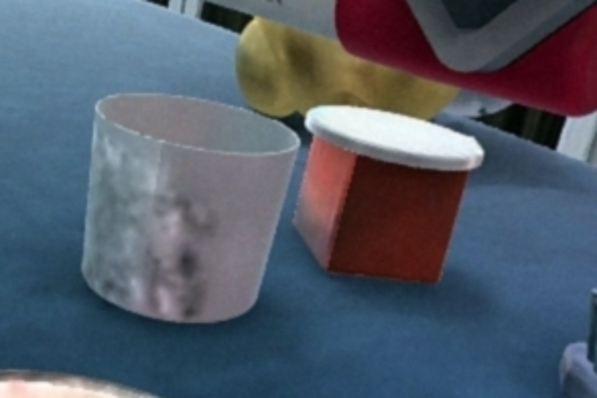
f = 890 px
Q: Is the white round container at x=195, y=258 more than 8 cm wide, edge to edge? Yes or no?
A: no
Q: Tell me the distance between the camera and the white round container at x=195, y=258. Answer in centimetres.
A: 21.4
